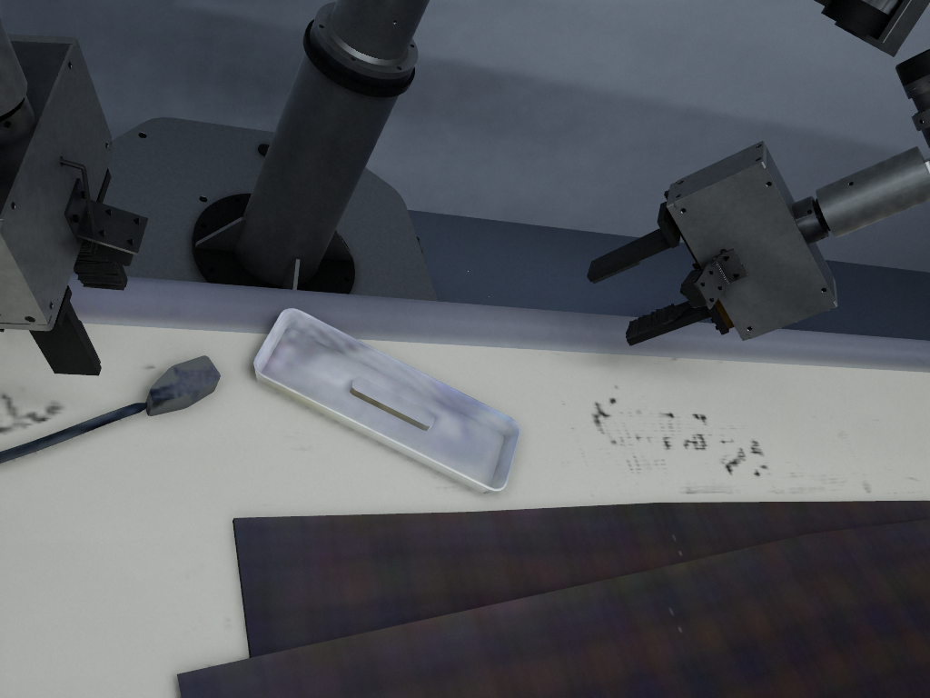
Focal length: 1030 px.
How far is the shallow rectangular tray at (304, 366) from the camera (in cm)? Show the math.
Physical size ≈ 22.8 cm
Edges: (266, 339), (513, 463)
Apparent size = √((513 − 266)² + (463 − 339)²) = 276 px
Distance from the camera = focal length × physical size / apparent size = 1030 × 22.8 / 276 = 85.1 cm
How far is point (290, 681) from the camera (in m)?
0.668
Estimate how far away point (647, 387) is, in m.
1.009
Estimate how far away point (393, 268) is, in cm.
164.9
